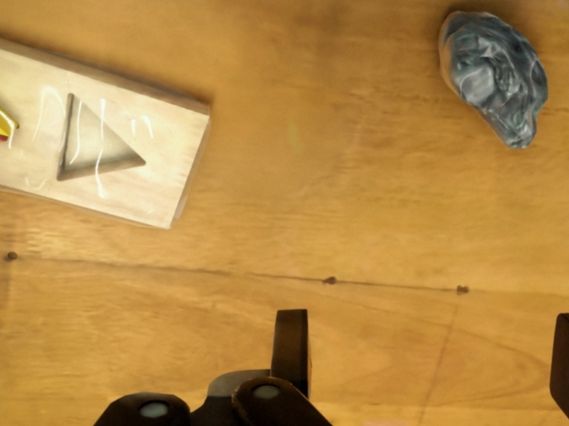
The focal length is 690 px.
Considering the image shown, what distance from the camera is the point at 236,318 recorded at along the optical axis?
13.02 inches

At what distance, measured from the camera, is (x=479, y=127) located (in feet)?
0.985

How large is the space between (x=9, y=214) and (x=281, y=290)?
0.125 meters

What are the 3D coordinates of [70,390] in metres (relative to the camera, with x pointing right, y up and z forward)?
(-0.104, -0.087, 0.338)

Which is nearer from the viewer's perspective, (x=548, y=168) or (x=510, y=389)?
(x=548, y=168)

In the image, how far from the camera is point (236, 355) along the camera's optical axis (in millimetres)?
341

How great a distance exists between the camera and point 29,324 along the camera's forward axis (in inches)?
12.52

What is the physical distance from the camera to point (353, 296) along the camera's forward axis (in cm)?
33.3

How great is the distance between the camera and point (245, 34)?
0.269 meters

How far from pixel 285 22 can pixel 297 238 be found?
98 mm

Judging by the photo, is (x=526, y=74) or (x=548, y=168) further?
(x=548, y=168)

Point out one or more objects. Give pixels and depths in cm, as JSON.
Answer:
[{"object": "crumpled silver foil", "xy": [488, 84], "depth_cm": 25.5}, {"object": "wooden board", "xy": [84, 147], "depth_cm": 26.5}]

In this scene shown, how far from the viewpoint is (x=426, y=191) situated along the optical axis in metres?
0.312

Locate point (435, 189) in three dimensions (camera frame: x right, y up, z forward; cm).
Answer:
(6.9, 1.1, 31.2)

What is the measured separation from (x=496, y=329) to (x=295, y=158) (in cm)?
14.6

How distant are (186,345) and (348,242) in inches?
3.67

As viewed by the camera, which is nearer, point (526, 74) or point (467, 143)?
point (526, 74)

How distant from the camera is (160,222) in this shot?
28.5 centimetres
